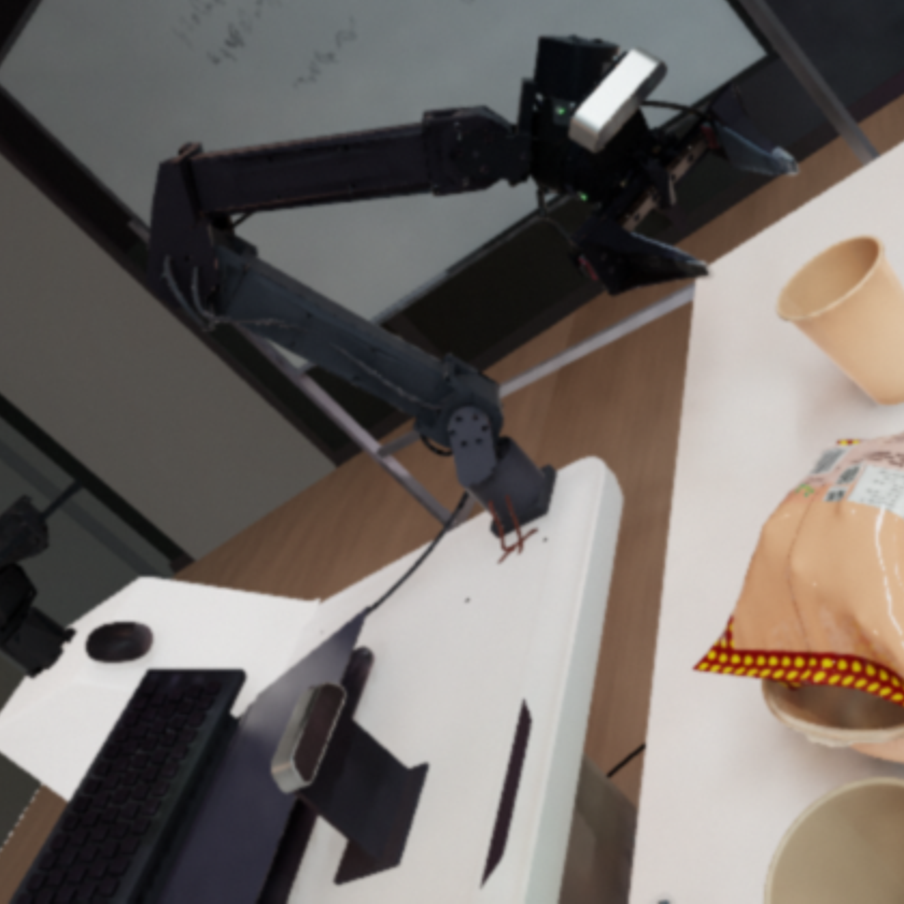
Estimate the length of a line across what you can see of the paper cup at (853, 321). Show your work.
True size ≈ 11.3 cm
Endpoints: (816, 254), (899, 404)
Apparent size = sqrt((899 - 816)^2 + (404 - 254)^2) = 171 px
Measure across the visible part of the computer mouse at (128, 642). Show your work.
True size ≈ 6.9 cm
Endpoints: (86, 642), (152, 642)
Apparent size = 152 - 86 = 66 px
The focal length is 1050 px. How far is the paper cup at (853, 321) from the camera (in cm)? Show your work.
Distance from the camera = focal length * true size / apparent size = 1050 * 11.3 / 171 = 69.4 cm
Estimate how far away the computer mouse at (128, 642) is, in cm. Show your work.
Distance from the camera = focal length * true size / apparent size = 1050 * 6.9 / 66 = 109.8 cm
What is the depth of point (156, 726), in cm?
101.8
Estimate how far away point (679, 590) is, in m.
0.714
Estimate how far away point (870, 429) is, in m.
0.692
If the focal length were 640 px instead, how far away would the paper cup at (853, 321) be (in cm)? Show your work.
Distance from the camera = focal length * true size / apparent size = 640 * 11.3 / 171 = 42.3 cm
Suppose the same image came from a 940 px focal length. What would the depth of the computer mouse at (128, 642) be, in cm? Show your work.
Distance from the camera = focal length * true size / apparent size = 940 * 6.9 / 66 = 98.3 cm
